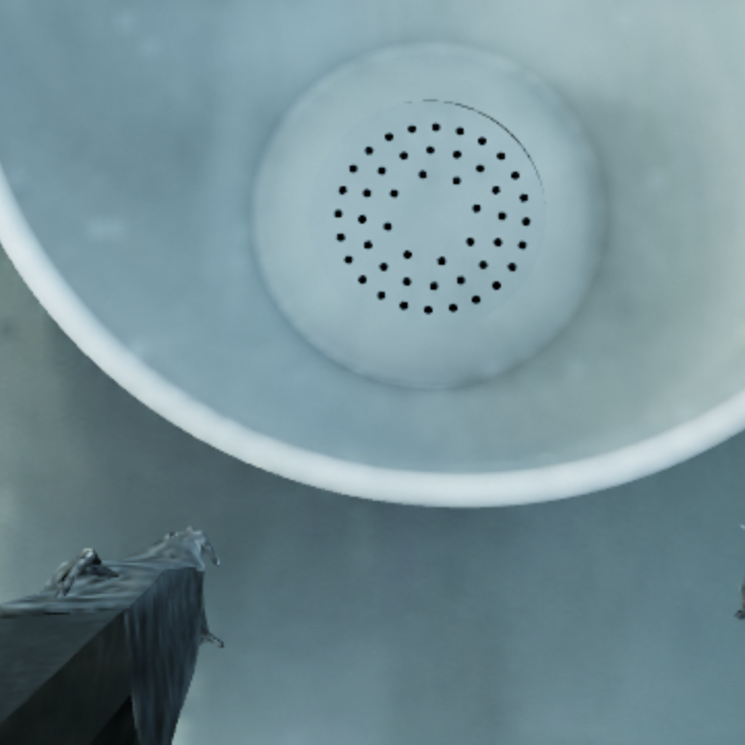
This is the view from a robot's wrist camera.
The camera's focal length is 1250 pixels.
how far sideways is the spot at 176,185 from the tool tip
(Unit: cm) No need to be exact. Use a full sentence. The arm's lateral step to align the jaws with the spot at 176,185 is 5 cm to the left.
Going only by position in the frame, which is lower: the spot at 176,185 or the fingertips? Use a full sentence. In the frame, the fingertips appear lower than the spot at 176,185.
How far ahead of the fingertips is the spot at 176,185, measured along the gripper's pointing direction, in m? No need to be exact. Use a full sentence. The forward distance from the fingertips along the tool axis to the spot at 176,185 is 0.10 m.
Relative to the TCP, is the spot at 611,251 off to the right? Yes.
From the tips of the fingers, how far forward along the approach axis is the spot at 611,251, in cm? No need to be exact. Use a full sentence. The approach-axis offset between the TCP and the spot at 611,251 is 11 cm.
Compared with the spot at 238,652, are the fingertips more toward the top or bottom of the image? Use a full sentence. The fingertips are closer to the top edge than the spot at 238,652.
